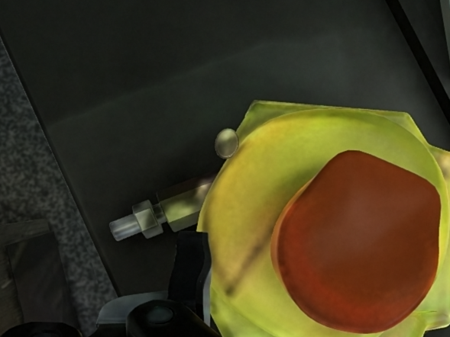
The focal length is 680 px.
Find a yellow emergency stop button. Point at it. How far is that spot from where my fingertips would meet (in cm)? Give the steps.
Where the fingertips would meet: at (347, 253), depth ≈ 17.1 cm
Yellow emergency stop button: at (355, 232), depth ≈ 16.3 cm
Ahead = object depth − fingertip depth = 16.3 − 17.1 = -0.8 cm
Right of the fingertips ≈ 0.1 cm
Down from the fingertips ≈ -0.6 cm
Distance = √(ahead² + right² + down²) = √((-0.8)² + 0.1² + (-0.6)²) = 1.0 cm
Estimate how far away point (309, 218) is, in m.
0.163
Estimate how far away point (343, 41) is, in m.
0.265
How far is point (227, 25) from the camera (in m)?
0.264
